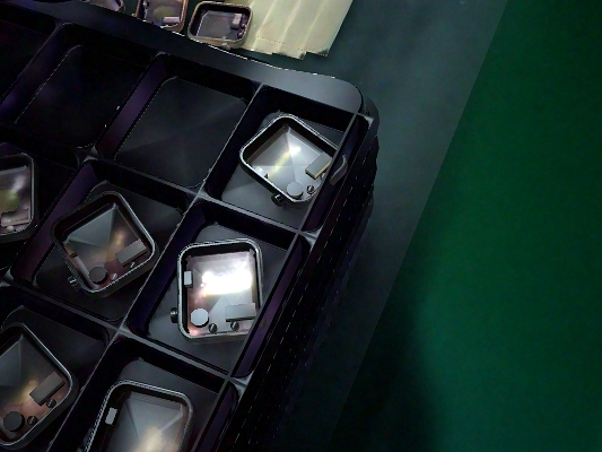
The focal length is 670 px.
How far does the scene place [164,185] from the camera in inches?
12.11

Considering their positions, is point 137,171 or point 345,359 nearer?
point 137,171

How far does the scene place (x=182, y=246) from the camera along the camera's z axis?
30.1 centimetres

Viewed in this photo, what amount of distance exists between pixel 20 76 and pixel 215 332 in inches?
6.76

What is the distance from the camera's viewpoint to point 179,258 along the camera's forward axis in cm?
29.3

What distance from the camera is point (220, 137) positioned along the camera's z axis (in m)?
0.335

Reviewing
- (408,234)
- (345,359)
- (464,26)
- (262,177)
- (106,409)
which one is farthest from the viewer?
(464,26)

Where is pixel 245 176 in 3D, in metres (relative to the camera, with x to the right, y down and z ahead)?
(-0.027, -0.024, 0.323)

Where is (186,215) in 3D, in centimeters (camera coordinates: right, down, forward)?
(-5.1, -0.5, 29.9)

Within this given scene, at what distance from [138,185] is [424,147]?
21.4 centimetres

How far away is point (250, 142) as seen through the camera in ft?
1.053

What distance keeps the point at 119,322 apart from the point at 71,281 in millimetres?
32

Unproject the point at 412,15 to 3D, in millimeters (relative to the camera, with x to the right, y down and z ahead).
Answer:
(85, -160, 512)

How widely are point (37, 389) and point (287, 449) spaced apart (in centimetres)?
14.7

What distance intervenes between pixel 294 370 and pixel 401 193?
0.152 m

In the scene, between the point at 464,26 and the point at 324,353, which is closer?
the point at 324,353

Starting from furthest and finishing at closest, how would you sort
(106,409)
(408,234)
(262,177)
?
1. (408,234)
2. (262,177)
3. (106,409)

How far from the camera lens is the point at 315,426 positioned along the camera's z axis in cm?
37.1

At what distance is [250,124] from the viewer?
13.01 inches

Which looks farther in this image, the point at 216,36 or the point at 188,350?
the point at 216,36

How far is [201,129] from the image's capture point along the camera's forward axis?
0.337 metres

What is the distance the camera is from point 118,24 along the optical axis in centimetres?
35.6

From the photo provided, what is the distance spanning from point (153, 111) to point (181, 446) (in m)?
0.171
